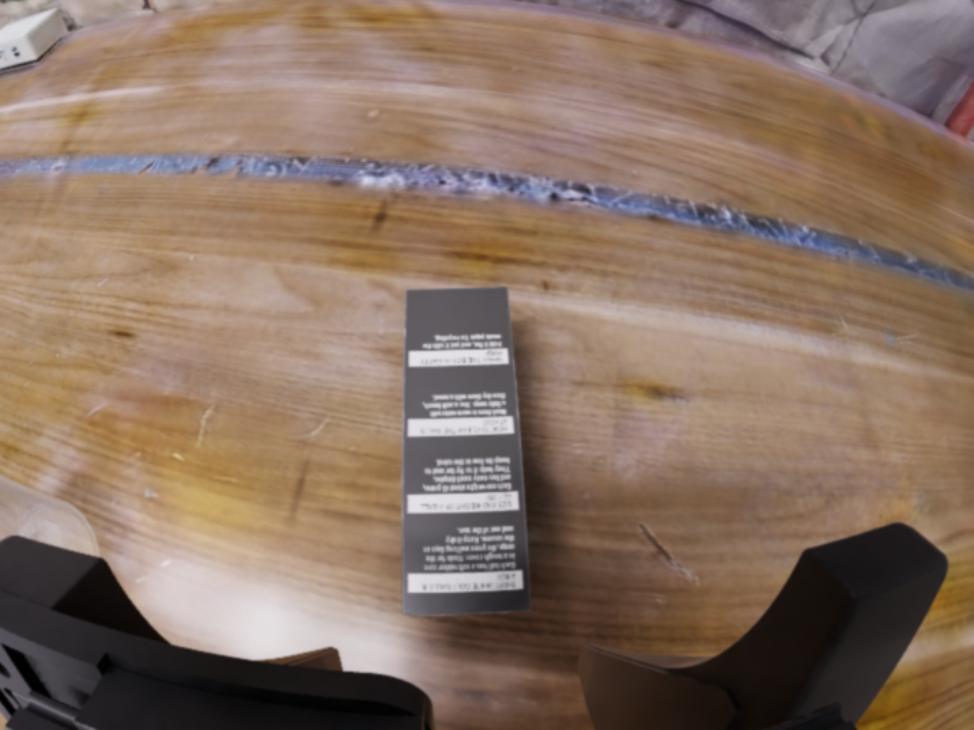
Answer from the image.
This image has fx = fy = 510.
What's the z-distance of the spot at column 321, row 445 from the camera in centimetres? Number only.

22.4

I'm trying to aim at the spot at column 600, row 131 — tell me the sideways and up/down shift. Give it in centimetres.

9.9 right / 18.7 up

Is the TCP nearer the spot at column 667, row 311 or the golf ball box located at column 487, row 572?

golf ball box located at column 487, row 572

